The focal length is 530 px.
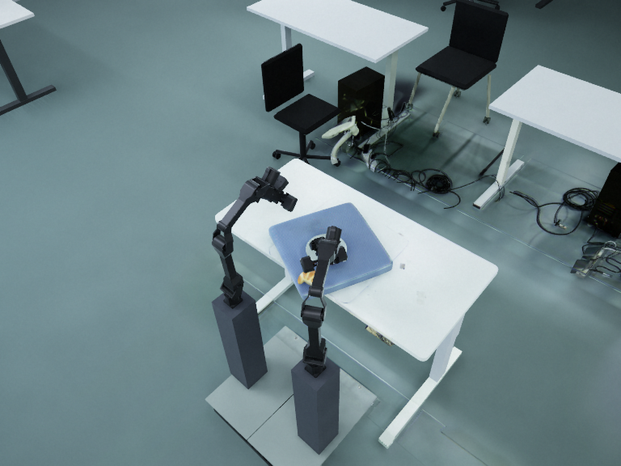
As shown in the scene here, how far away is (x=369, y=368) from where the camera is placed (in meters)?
2.891

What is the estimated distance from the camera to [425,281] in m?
2.281

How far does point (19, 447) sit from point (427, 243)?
7.329 feet

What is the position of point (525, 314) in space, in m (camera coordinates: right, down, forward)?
(1.254, 0.475, 3.106)

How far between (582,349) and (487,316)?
0.519 m

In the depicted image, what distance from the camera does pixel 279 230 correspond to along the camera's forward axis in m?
2.445

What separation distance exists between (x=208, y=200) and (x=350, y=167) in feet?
3.621

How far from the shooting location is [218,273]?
3384 millimetres

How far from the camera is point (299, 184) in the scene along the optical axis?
8.997ft

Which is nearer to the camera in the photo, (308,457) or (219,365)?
(308,457)

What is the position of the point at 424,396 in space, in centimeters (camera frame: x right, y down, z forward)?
(58.8, 83.8, 273.5)

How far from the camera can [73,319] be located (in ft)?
10.396

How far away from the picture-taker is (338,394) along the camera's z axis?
229.3 cm

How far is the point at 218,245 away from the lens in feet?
6.847

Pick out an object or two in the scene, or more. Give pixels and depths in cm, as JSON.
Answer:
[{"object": "office chair", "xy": [307, 121], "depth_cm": 364.0}]

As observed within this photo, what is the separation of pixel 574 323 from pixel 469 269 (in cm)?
116.0

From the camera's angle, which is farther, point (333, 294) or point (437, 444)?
point (437, 444)

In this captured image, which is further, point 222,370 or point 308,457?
point 222,370
